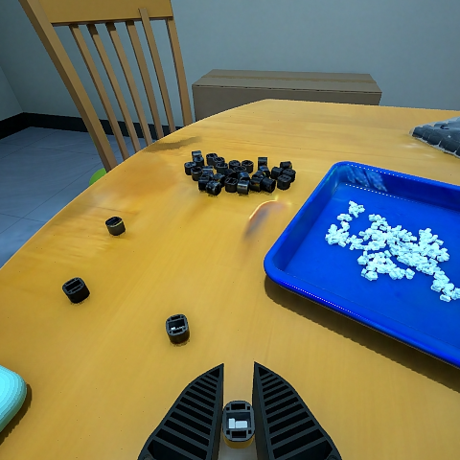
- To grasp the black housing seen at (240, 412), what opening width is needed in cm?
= 1.4
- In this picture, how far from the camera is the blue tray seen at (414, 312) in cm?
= 20.4
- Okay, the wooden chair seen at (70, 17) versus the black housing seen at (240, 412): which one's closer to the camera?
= black housing
